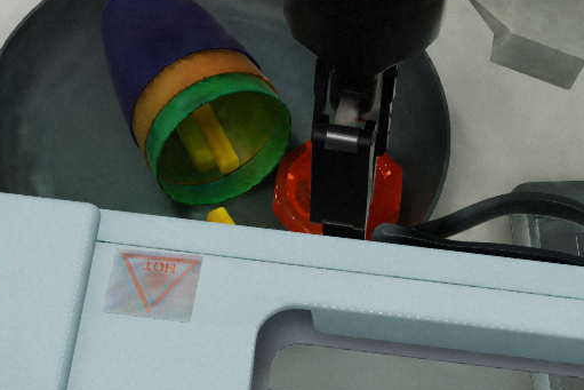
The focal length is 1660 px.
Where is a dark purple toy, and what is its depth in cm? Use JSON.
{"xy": [140, 21], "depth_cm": 87.3}
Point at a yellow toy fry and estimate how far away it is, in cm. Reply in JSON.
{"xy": [206, 160], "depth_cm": 88.2}
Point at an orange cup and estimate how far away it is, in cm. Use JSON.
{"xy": [166, 86], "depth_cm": 83.9}
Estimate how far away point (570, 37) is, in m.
0.685
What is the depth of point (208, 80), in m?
0.835
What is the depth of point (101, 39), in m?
0.939
